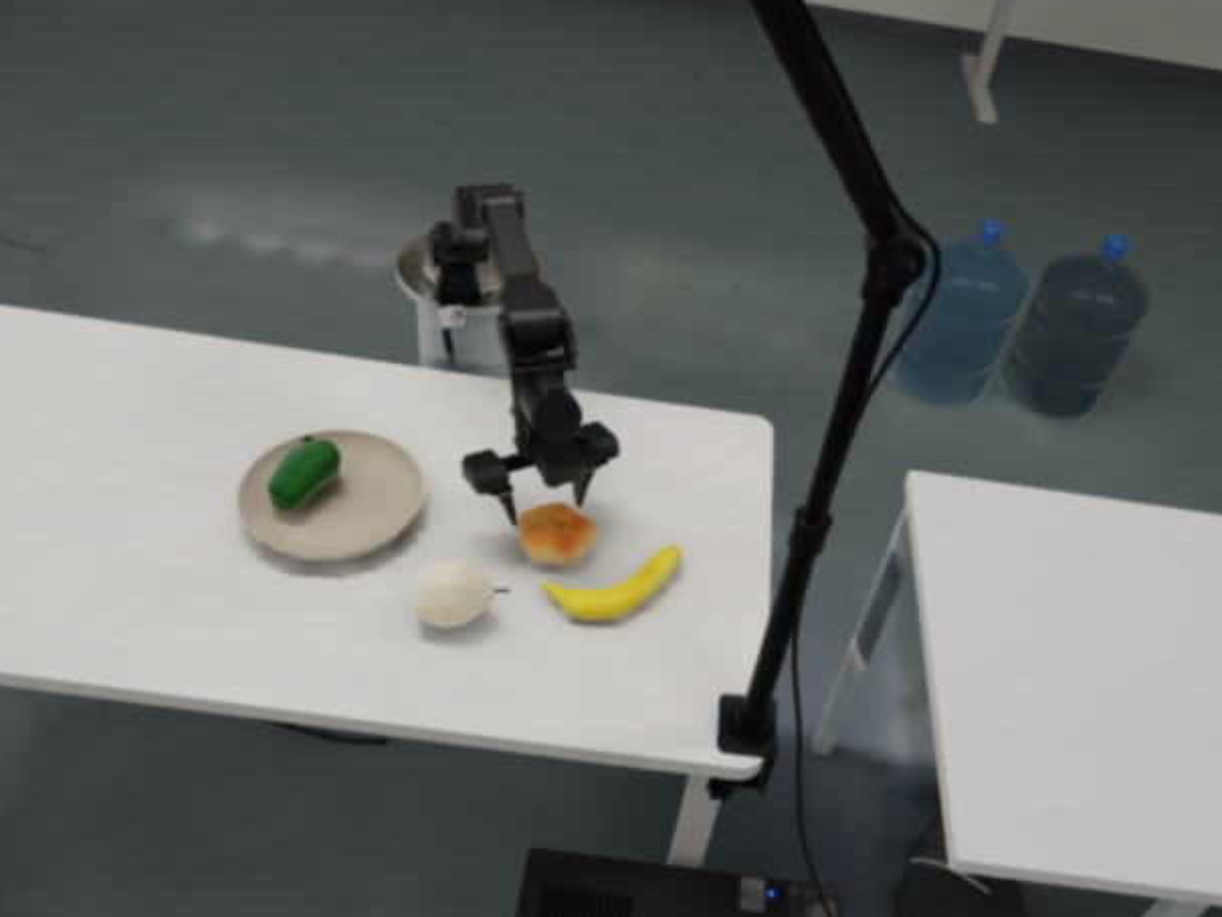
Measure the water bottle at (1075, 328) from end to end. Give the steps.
Actual size ≈ 51.7 cm
Edges: (1034, 411), (1122, 236)
Size in pixels = √((1122 − 1034)² + (411 − 236)²) = 196 px
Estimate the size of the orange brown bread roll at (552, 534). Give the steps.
Actual size ≈ 9.7 cm
Edges: (519, 534), (597, 534)
Size in pixels = 597 − 519 = 78 px
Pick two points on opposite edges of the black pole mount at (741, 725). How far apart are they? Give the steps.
Actual size ≈ 6.6 cm
Edges: (717, 723), (777, 728)
Size in pixels = √((777 − 717)² + (728 − 723)²) = 60 px
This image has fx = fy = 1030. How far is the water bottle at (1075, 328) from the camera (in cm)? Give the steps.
Distance = focal length × actual size / size in pixels = 1030 × 51.7 / 196 = 271.7 cm
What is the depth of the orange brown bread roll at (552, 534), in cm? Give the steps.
Distance = focal length × actual size / size in pixels = 1030 × 9.7 / 78 = 128.1 cm
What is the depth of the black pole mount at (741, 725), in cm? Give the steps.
Distance = focal length × actual size / size in pixels = 1030 × 6.6 / 60 = 113.3 cm
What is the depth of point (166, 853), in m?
1.715
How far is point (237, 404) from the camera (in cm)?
142.4
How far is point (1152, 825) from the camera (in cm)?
113.4
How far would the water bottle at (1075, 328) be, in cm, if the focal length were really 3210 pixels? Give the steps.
Distance = focal length × actual size / size in pixels = 3210 × 51.7 / 196 = 846.7 cm
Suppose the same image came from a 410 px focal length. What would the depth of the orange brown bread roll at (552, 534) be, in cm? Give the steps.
Distance = focal length × actual size / size in pixels = 410 × 9.7 / 78 = 51.0 cm
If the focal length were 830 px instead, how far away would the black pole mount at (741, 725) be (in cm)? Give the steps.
Distance = focal length × actual size / size in pixels = 830 × 6.6 / 60 = 91.3 cm
